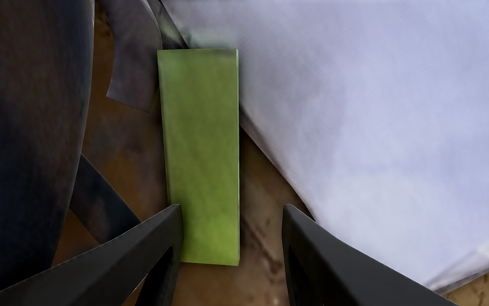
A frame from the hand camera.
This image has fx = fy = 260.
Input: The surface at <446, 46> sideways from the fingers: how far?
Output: Right: 67 millimetres.
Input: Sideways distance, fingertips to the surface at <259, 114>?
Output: Right: 9 millimetres.
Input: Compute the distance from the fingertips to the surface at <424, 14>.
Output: 91 millimetres.
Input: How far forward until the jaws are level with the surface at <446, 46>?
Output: 11 millimetres.
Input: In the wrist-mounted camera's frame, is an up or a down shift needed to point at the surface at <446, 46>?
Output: Up.
